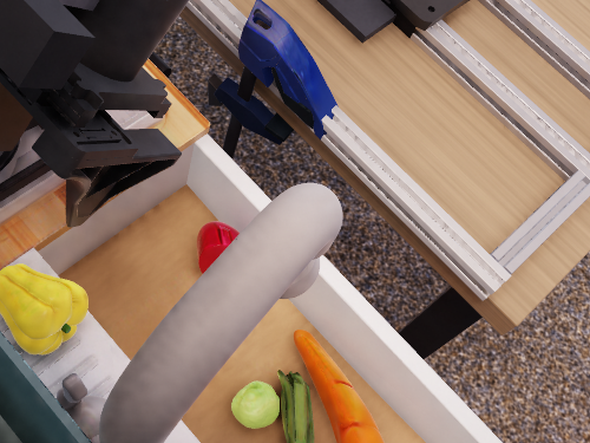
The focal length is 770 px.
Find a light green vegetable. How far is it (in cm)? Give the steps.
Pixel: (249, 401)
Edges: (240, 422), (273, 389)
Apparent size = √((273 - 240)² + (422 - 389)²) = 47 px
Real size ≈ 3.4 cm
Depth = focal length · real size / apparent size = 770 · 3.4 / 47 = 55.7 cm
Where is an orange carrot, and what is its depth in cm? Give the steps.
Pixel: (335, 386)
Edges: (323, 406), (356, 392)
Apparent size = √((356 - 323)² + (406 - 392)²) = 36 px
Real size ≈ 2.8 cm
Depth = focal length · real size / apparent size = 770 · 2.8 / 36 = 59.9 cm
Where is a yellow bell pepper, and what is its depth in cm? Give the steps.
Pixel: (47, 318)
Edges: (12, 266), (68, 339)
Apparent size = √((68 - 12)² + (339 - 266)²) = 92 px
Real size ≈ 5.7 cm
Depth = focal length · real size / apparent size = 770 · 5.7 / 92 = 47.7 cm
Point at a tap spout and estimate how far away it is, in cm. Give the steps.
Pixel: (169, 370)
Edges: (180, 298), (238, 347)
Apparent size = √((238 - 180)² + (347 - 298)²) = 76 px
Real size ≈ 2.6 cm
Depth = focal length · real size / apparent size = 770 · 2.6 / 76 = 26.3 cm
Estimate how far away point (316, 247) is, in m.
0.288
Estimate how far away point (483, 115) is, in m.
0.623
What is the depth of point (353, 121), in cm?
60.1
